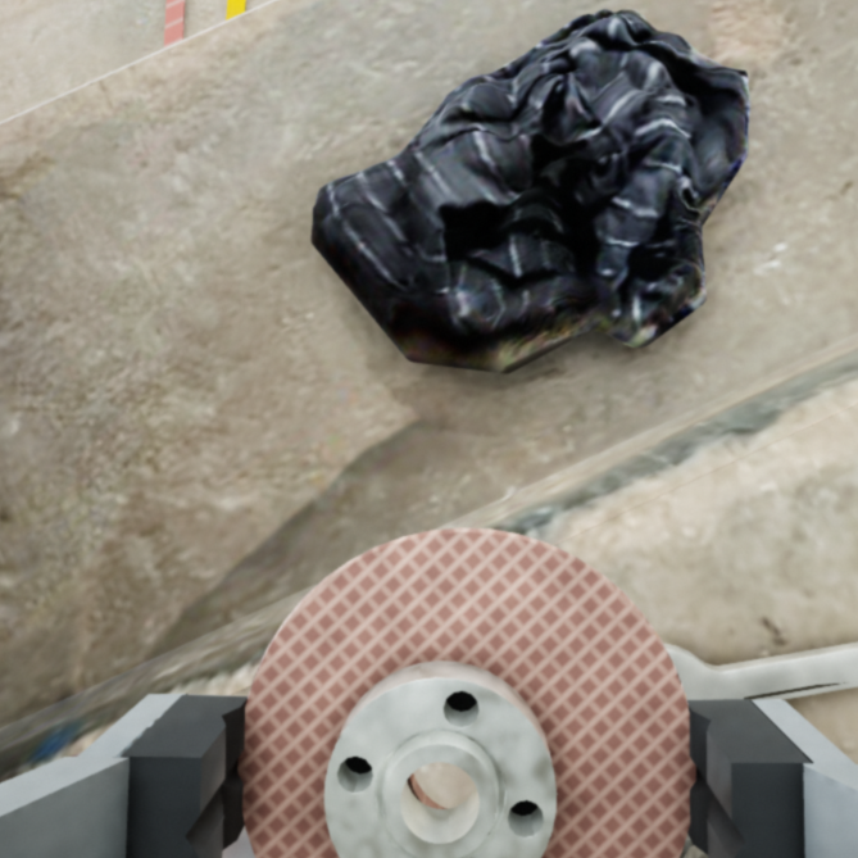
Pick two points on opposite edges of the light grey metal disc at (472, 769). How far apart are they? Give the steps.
Actual span ≈ 2.9 cm
Edges: (327, 769), (553, 769)
Apparent span = 553 - 327 = 226 px
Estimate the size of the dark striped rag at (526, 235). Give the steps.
Actual span ≈ 15.9 cm
Edges: (388, 337), (746, 73)
Apparent span = √((746 - 388)² + (337 - 73)²) = 445 px
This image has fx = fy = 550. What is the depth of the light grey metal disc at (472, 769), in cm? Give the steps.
Depth = focal length · actual span / apparent span = 550 · 2.9 / 226 = 7.1 cm
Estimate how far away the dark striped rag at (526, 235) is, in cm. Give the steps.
Depth = focal length · actual span / apparent span = 550 · 15.9 / 445 = 19.7 cm
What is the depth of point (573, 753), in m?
0.076
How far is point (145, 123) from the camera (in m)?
0.250
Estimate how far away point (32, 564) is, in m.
0.234
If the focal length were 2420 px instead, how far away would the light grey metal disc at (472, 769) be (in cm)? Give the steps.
Depth = focal length · actual span / apparent span = 2420 · 2.9 / 226 = 31.1 cm
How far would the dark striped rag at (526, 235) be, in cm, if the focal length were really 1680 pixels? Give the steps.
Depth = focal length · actual span / apparent span = 1680 · 15.9 / 445 = 60.0 cm
